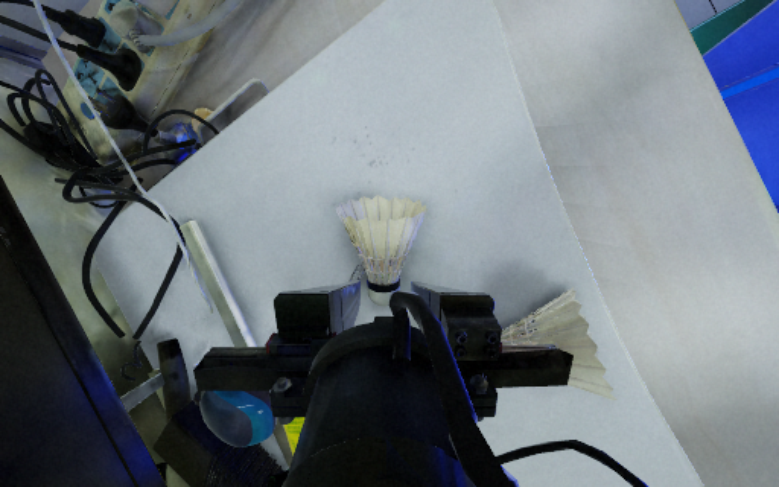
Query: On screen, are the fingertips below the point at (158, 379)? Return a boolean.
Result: False.
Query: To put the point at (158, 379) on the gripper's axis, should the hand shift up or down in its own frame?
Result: Down.
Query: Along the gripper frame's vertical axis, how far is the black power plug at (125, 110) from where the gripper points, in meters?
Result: Up: 0.140 meters.
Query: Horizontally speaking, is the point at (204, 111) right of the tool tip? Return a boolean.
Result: False
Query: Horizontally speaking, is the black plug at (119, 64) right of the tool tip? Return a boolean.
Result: False
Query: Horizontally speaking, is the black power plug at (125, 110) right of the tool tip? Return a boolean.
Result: False
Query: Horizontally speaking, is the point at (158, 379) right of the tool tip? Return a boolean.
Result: False
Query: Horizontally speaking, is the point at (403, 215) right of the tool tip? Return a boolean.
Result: True
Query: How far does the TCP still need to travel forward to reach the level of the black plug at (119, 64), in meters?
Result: Approx. 0.122 meters.
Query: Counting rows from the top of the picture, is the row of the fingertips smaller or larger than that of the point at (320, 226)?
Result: Larger.
